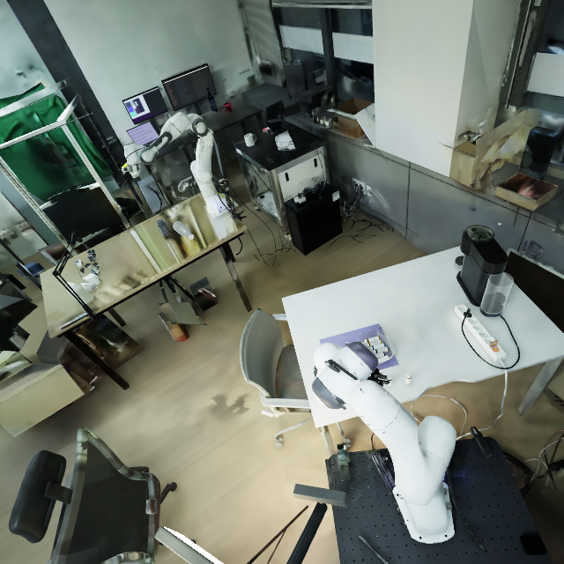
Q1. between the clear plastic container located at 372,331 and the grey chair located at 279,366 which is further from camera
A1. The grey chair

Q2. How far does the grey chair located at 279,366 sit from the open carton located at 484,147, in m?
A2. 1.89 metres

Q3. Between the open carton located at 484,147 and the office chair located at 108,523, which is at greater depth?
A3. The open carton

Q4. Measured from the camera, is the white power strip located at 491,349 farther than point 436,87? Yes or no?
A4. No

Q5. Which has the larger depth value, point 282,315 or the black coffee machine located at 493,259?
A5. Point 282,315

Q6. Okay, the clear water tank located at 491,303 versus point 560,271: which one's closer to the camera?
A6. The clear water tank located at 491,303

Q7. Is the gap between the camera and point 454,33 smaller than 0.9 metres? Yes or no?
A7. No

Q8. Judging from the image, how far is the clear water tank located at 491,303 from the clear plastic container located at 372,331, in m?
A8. 0.57 metres

